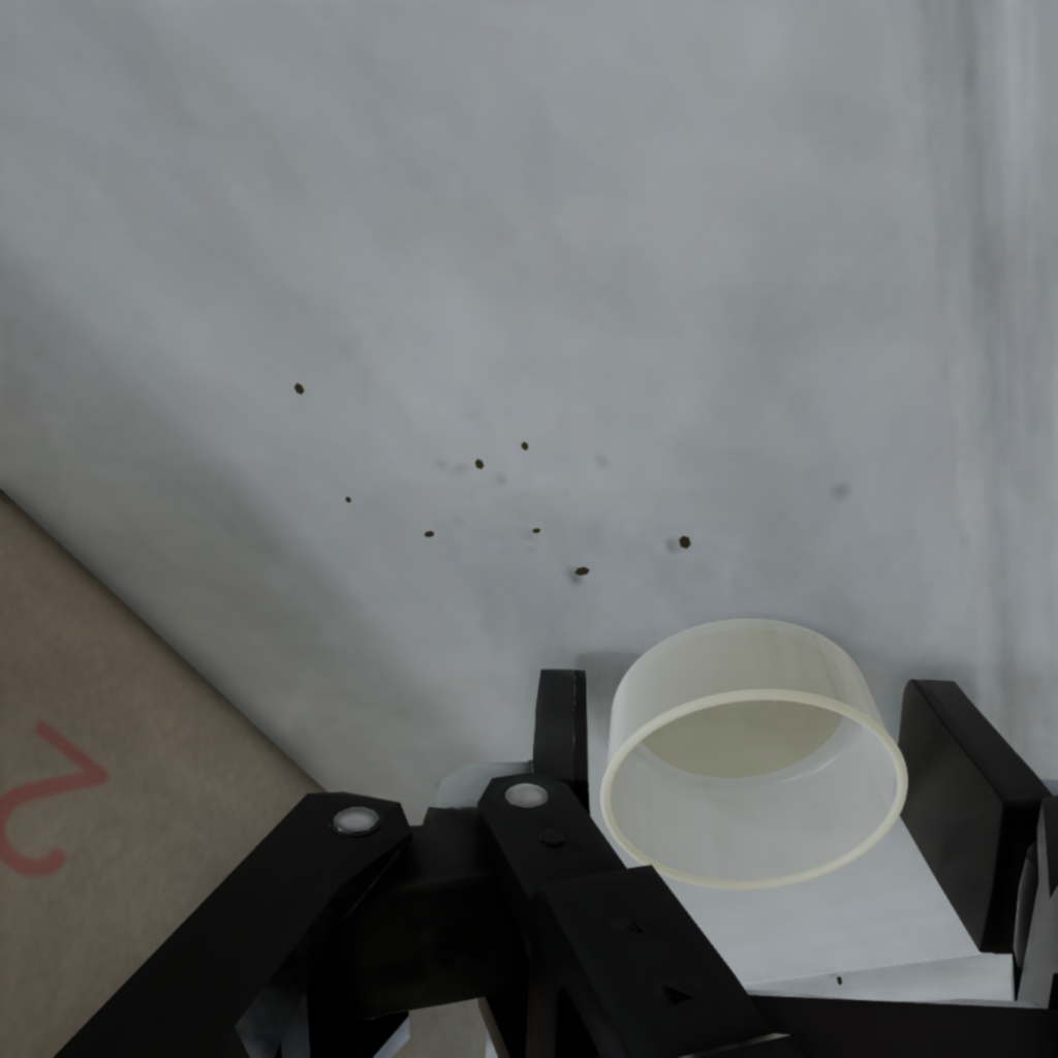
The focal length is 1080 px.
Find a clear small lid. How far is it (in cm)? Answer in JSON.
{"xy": [772, 753], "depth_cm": 18.4}
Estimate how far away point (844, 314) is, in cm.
13.5
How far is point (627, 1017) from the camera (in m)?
0.083
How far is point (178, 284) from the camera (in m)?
0.135
